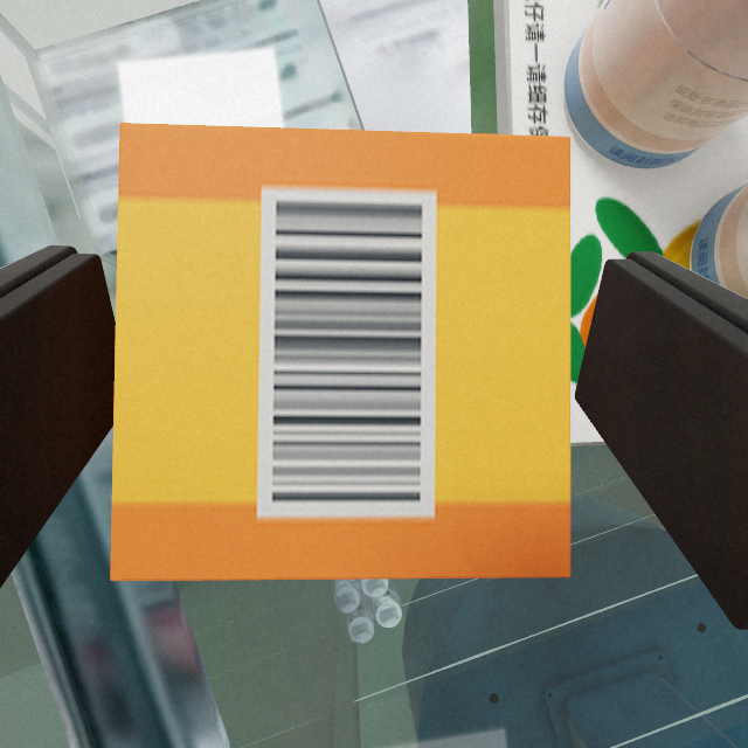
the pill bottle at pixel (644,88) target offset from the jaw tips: 5.8 cm right, then 3.0 cm up, then 4.9 cm forward
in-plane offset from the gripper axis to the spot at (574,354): 5.4 cm right, then 2.8 cm down
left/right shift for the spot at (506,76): 3.9 cm right
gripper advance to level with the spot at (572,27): 8.9 cm
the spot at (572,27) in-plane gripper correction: 5.6 cm right, then 4.3 cm up
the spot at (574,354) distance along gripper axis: 4.7 cm
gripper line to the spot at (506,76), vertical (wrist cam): 3.3 cm up
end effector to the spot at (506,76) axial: 8.3 cm
